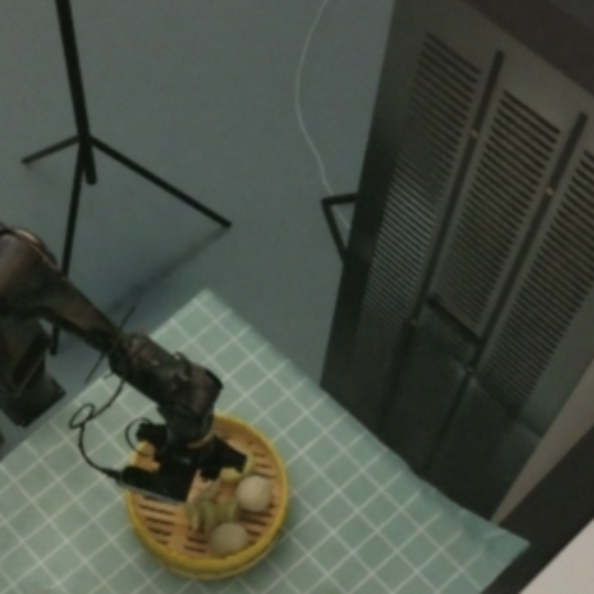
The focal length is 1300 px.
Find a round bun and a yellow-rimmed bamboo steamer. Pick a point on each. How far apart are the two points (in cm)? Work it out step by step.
Round bun: at (224, 546), depth ≈ 172.4 cm
Yellow-rimmed bamboo steamer: at (198, 568), depth ≈ 173.9 cm
Gap in the image plane ≈ 4.7 cm
Depth gap = 173.9 - 172.4 = 1.5 cm
Distance = √(gap in the image plane² + depth gap²) = √(4.7² + 1.5²) = 4.9 cm
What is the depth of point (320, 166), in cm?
289.7
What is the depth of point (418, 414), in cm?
216.1
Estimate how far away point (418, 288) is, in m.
1.85
